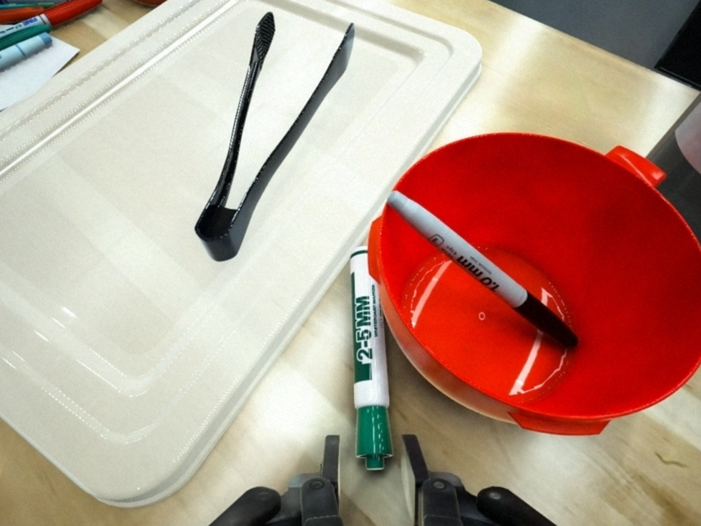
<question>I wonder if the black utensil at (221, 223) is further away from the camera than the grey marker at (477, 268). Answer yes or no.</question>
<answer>Yes</answer>
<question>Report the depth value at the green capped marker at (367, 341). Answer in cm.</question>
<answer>Approx. 22 cm</answer>
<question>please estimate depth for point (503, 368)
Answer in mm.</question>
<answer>Approx. 228 mm</answer>
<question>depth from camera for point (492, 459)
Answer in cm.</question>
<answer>Approx. 21 cm</answer>
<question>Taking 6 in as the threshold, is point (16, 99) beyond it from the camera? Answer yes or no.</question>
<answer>Yes</answer>
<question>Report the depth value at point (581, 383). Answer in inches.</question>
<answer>Approx. 8 in</answer>
